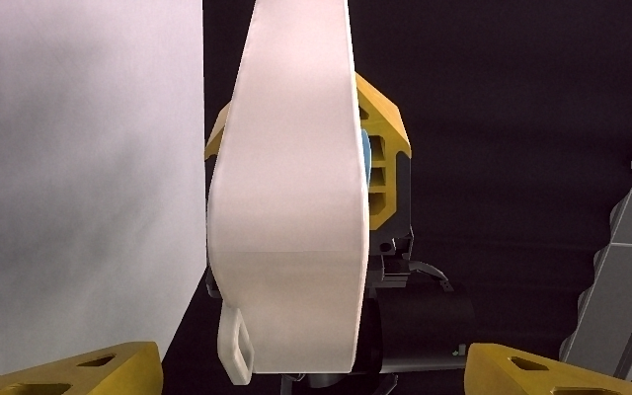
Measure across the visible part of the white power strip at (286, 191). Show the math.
Actual span ≈ 2.7 cm
Opposite edges: (209, 190), (368, 194)
Apparent span = √((368 - 209)² + (194 - 190)²) = 159 px
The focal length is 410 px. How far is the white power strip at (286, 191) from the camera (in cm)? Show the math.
Distance from the camera = focal length × actual span / apparent span = 410 × 2.7 / 159 = 7.0 cm
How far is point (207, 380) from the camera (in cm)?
174.1
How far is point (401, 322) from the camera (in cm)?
24.9
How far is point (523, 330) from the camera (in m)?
1.64
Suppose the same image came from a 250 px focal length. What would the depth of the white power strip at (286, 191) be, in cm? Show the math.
Distance from the camera = focal length × actual span / apparent span = 250 × 2.7 / 159 = 4.2 cm
